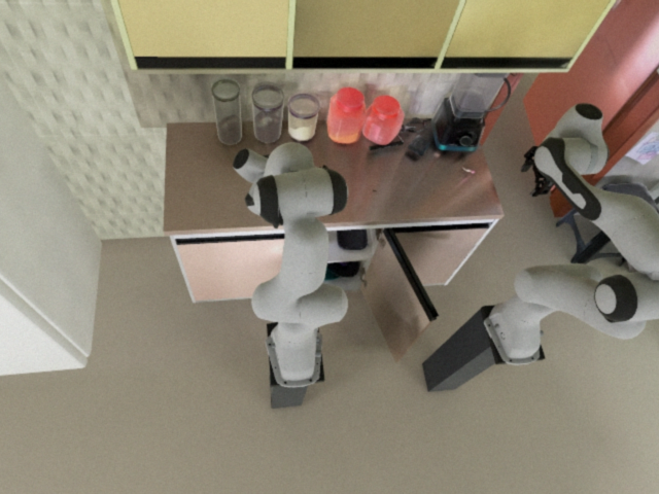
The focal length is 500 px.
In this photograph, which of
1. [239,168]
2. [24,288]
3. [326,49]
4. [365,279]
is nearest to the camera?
[326,49]

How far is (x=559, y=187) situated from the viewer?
124.9 centimetres

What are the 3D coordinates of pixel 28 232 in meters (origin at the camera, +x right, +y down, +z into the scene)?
(-1.044, -0.052, 1.714)

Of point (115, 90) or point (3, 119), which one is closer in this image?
point (3, 119)

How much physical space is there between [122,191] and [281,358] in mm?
1261

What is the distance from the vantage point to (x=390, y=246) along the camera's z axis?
1927mm

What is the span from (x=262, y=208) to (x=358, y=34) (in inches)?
21.34

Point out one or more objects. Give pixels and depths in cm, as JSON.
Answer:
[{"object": "tall clear canister", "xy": [230, 132], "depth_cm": 185.2}, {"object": "open cabinet door", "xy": [397, 326], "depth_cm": 211.1}, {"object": "large red plastic jar", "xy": [340, 122], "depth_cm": 186.6}, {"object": "black plastic stool", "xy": [582, 253], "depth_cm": 279.2}]

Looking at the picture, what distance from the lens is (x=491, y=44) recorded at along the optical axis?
1362 millimetres

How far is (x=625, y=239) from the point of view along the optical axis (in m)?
1.113

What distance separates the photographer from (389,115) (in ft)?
6.141

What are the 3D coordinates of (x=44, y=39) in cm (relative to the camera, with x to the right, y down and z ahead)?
(-89.3, -65.1, 155.2)

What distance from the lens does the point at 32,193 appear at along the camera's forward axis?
176.4cm

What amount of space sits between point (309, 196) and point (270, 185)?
0.292ft

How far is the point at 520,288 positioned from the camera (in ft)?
4.672

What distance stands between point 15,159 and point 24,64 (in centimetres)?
31.0

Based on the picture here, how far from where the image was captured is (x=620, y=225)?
112.7cm

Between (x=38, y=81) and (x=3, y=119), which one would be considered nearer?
(x=3, y=119)
